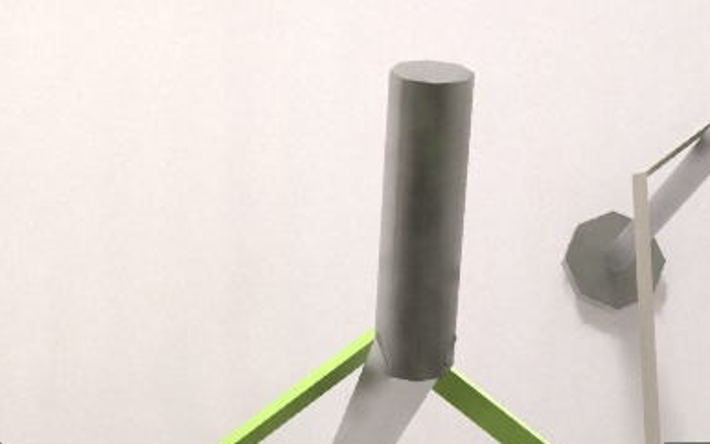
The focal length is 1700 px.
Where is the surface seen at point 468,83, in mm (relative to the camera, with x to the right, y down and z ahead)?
(10, -13, 156)

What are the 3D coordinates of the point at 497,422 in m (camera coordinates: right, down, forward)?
(0.016, 0.023, 0.194)

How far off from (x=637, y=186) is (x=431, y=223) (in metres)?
0.271

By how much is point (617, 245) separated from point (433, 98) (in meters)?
0.367

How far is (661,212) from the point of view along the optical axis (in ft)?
1.540

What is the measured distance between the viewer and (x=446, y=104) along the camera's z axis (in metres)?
0.155

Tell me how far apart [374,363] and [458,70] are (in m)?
0.031

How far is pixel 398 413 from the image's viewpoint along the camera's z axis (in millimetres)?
185

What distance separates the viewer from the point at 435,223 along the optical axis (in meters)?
0.159

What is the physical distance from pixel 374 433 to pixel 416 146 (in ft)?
0.179

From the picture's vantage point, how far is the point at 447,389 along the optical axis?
19.8 centimetres

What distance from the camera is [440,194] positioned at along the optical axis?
0.520ft

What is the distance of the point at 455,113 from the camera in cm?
15.6

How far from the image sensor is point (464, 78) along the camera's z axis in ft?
0.513

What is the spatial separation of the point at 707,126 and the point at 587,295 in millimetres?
114

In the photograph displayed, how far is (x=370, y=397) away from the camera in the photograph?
0.183m

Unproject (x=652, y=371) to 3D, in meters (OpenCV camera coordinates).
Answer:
(0.071, 0.036, 0.408)
